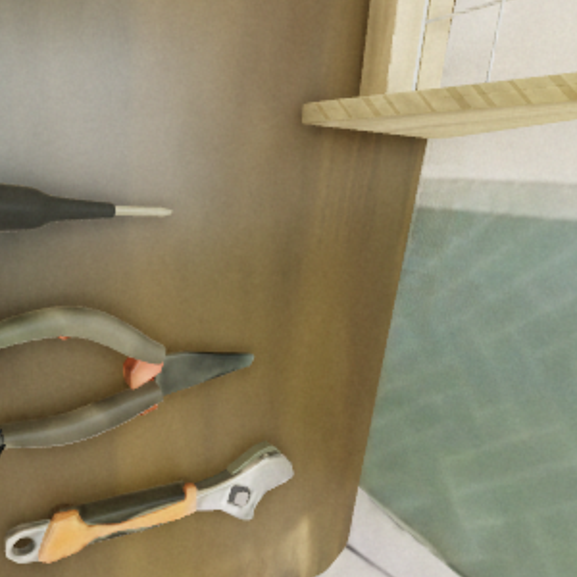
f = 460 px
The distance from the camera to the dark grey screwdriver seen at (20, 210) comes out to 7.4 inches.
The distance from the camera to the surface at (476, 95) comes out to 9.7 inches.
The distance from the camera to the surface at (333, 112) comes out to 11.3 inches.
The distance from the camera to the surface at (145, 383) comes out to 10.2 inches.
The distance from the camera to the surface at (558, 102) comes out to 9.1 inches.
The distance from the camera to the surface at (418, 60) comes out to 12.3 inches.
